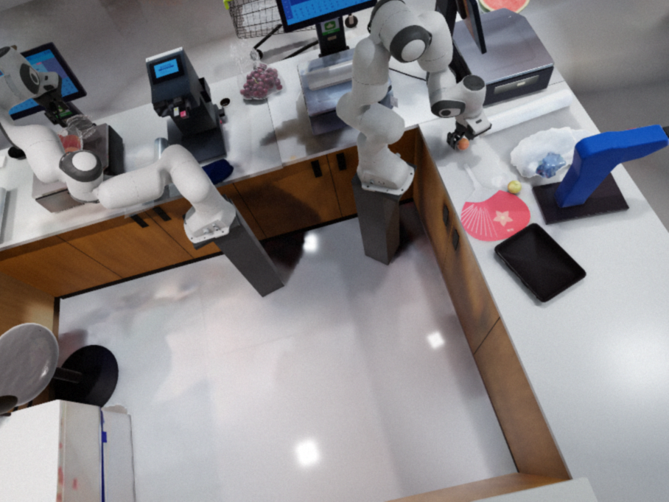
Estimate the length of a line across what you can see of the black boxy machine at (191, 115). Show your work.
Physical span ≈ 47.8 cm
Edges: (163, 52), (211, 160)
Span in pixels = √((211 - 163)² + (160 - 52)²) = 118 px
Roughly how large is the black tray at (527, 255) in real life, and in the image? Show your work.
Physical span ≈ 23.3 cm
Edges: (515, 234), (565, 289)
Span in pixels = √((565 - 515)² + (289 - 234)²) = 74 px
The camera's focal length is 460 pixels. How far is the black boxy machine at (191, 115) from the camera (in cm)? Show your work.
Depth = focal length × physical span / span in pixels = 460 × 47.8 / 118 = 186.3 cm
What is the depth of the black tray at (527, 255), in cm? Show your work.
Depth = focal length × physical span / span in pixels = 460 × 23.3 / 74 = 144.8 cm
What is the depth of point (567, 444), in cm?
132.2
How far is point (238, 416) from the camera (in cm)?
231.8
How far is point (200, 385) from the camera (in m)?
2.431
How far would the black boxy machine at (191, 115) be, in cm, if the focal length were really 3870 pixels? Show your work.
Depth = focal length × physical span / span in pixels = 3870 × 47.8 / 118 = 1567.7 cm
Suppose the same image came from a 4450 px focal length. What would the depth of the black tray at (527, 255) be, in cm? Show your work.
Depth = focal length × physical span / span in pixels = 4450 × 23.3 / 74 = 1401.1 cm
